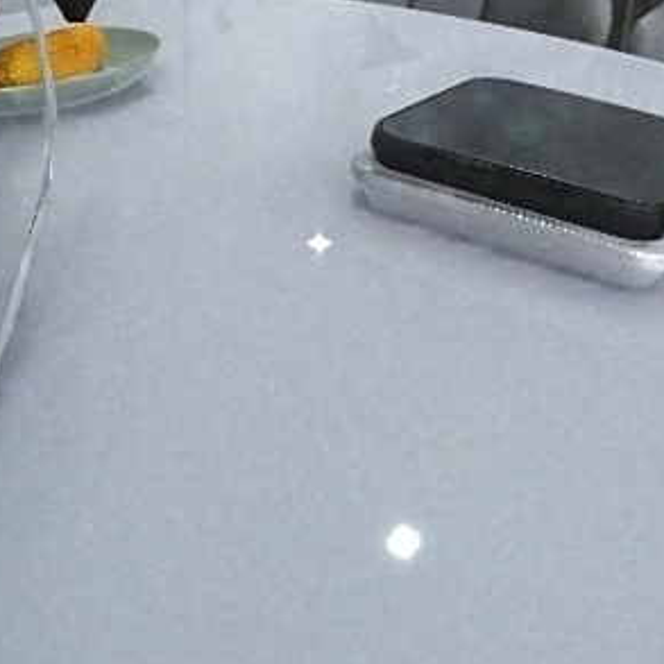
[request] Which has more distance from the camera: the point at (94, 57) or the point at (479, 202)?
[reply] The point at (94, 57)
[request] Work out how far the point at (87, 3) is from the camera's viewpoint. Report lengths in metres.
[reply] 0.349 m
[request] How far back from the lens is the point at (5, 87) in metres?
[reply] 0.355 m
[request] The point at (615, 116) vs the point at (427, 193), which is nearer the lens?
[reply] The point at (427, 193)
[request] Can you tell how far the point at (631, 182) is from the camera in metres?
[reply] 0.231 m
[request] Estimate, in the real 3D scene, the distance from the point at (94, 57) to the point at (631, 182). Report lengths in metres.
[reply] 0.380 m
